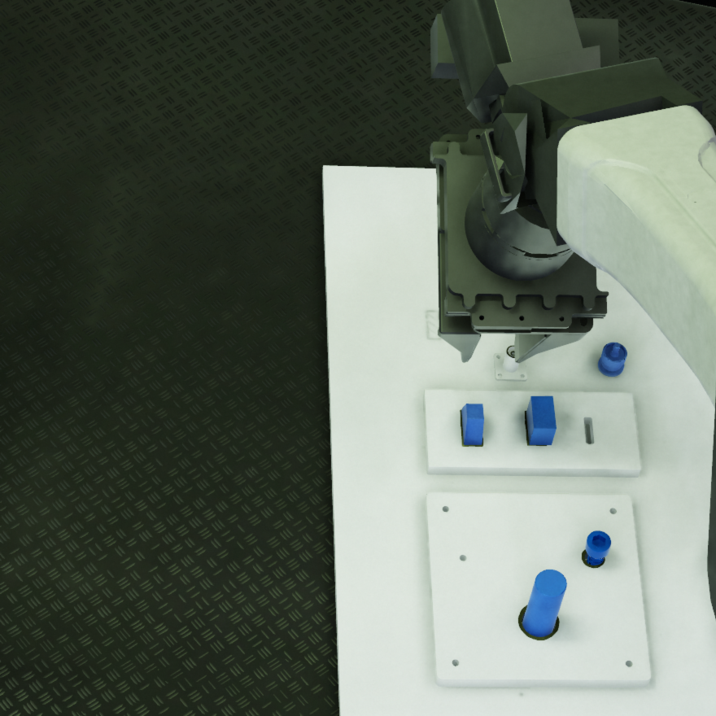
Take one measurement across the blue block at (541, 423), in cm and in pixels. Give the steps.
Real span ~ 2.6 cm
Endpoints: (541, 396), (541, 445)
Span in pixels = 445 - 396 = 49 px
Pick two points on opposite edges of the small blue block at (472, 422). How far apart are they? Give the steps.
Real span ~ 2.3 cm
Endpoints: (472, 403), (472, 445)
Span in pixels = 445 - 403 = 42 px
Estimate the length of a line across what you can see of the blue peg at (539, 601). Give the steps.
Real span ~ 1.6 cm
Endpoints: (529, 598), (559, 607)
Span in pixels = sqrt((559 - 529)**2 + (607 - 598)**2) = 31 px
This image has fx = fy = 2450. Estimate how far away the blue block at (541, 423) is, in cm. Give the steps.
Depth = focal length * real span / span in pixels = 2450 * 2.6 / 49 = 130.0 cm
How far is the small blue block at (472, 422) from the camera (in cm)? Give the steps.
Depth = focal length * real span / span in pixels = 2450 * 2.3 / 42 = 134.2 cm
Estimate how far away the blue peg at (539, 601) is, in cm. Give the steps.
Depth = focal length * real span / span in pixels = 2450 * 1.6 / 31 = 126.5 cm
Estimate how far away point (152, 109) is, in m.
1.456
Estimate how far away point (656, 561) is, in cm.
130.4
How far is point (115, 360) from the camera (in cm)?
135.1
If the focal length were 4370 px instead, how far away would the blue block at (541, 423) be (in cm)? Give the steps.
Depth = focal length * real span / span in pixels = 4370 * 2.6 / 49 = 231.9 cm
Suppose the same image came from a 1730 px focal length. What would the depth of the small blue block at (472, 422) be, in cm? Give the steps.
Depth = focal length * real span / span in pixels = 1730 * 2.3 / 42 = 94.7 cm
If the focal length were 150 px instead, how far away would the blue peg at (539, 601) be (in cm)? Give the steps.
Depth = focal length * real span / span in pixels = 150 * 1.6 / 31 = 7.7 cm
